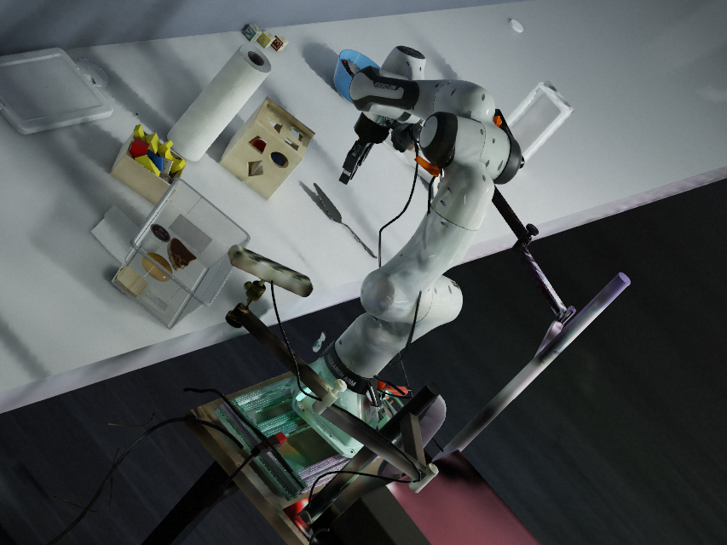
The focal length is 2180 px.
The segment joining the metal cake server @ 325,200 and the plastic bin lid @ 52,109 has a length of 2.5 ft.
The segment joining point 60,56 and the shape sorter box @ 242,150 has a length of 1.5 ft.
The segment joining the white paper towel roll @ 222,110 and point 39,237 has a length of 2.2 ft.
